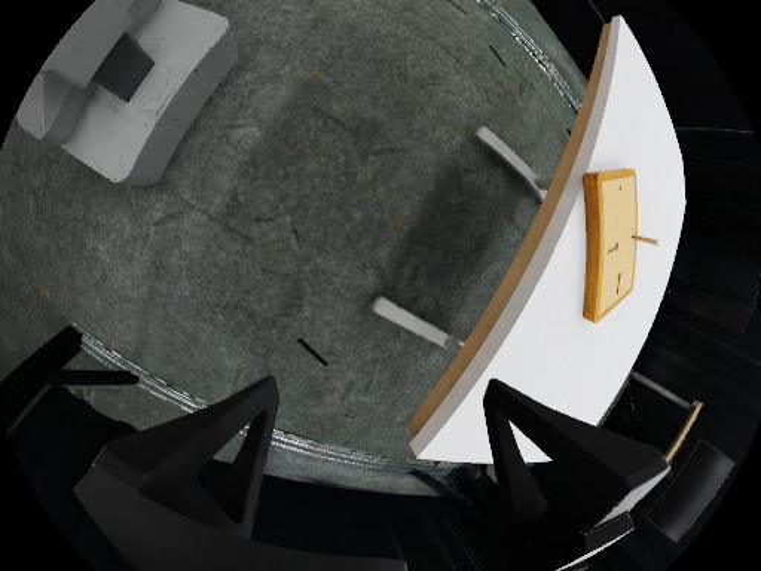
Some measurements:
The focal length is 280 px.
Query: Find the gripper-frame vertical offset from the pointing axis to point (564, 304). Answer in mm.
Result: down by 32mm
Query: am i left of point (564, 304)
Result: yes
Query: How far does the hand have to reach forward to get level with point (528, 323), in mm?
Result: 126mm
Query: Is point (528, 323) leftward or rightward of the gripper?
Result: right
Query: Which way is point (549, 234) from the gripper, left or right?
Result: right
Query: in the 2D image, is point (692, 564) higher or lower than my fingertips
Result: lower
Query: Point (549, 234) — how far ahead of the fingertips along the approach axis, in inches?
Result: 6.3in
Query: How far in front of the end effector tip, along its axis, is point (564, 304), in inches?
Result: 5.7in
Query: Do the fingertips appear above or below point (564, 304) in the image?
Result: below
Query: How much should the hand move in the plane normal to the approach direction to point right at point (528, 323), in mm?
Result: right by 141mm and down by 42mm
